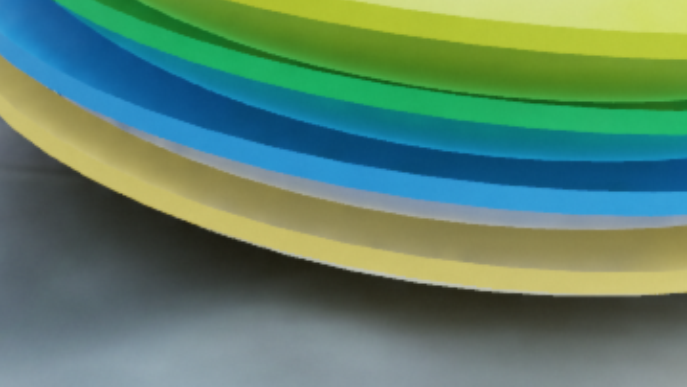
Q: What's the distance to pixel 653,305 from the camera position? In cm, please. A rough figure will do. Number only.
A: 18
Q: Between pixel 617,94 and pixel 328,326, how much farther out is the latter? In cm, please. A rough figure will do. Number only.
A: 3
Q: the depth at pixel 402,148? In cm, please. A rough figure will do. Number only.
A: 18
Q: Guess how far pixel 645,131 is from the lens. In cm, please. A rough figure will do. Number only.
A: 13
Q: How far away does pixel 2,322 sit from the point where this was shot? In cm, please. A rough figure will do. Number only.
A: 16
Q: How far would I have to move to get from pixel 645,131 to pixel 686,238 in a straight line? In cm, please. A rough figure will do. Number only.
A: 6
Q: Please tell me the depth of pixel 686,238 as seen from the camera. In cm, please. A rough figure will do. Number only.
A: 17
